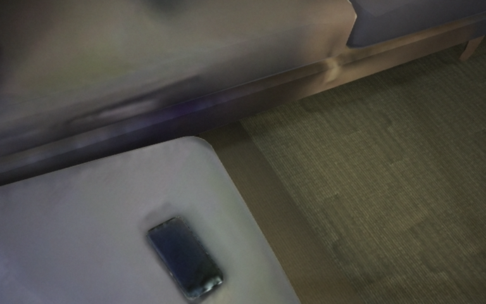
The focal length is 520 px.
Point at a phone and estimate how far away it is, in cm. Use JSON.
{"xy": [176, 253], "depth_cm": 94.4}
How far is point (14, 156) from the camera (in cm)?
121.2
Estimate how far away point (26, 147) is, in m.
1.186
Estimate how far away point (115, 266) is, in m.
0.920
